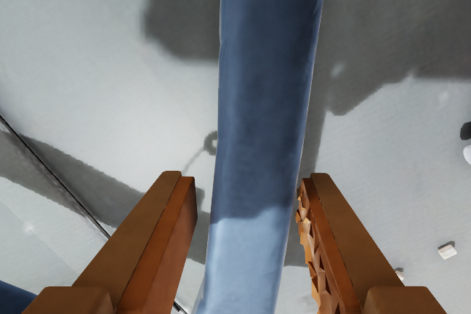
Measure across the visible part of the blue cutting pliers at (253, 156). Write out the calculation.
Actual size ≈ 1.6 cm
Opposite edges: (215, 153), (300, 161)
Apparent size = √((300 - 215)² + (161 - 153)²) = 85 px
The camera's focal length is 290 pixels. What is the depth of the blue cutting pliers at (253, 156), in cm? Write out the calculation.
Distance from the camera = focal length × actual size / apparent size = 290 × 1.6 / 85 = 5.5 cm
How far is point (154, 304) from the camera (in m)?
0.039
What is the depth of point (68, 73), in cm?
9.4
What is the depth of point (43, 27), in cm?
8.8
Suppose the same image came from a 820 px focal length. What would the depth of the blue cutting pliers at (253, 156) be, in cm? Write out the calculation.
Distance from the camera = focal length × actual size / apparent size = 820 × 1.6 / 85 = 15.4 cm
